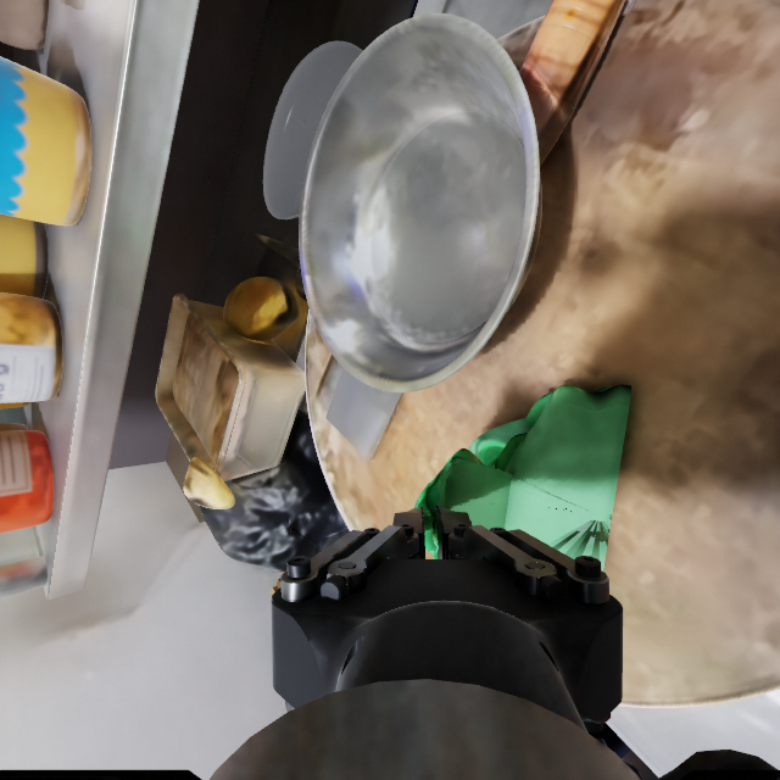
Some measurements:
Q: How far must the end effector travel sideways and vertically to aim directly at the metal bowl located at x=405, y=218? Give it in mm. Return JSON. Count left and up as positive.
A: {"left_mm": 15, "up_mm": 183}
Q: Does the shiny golden-brown ball lie closer than 700 mm to the tips of the claw? Return JSON.
A: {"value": true}
Q: How far must the end effector move forward until its tips are level with the metal bowl? Give it in mm. Return JSON.
A: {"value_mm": 81}
